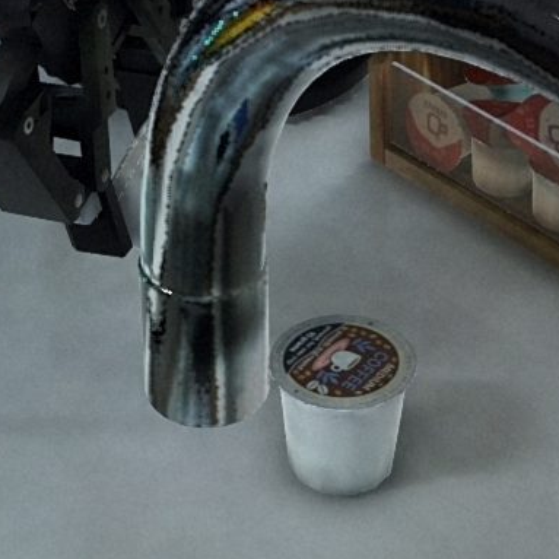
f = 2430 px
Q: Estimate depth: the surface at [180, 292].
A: Around 20.6 inches
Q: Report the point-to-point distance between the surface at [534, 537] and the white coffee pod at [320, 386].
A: Around 3.5 inches
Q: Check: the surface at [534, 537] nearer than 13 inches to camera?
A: No
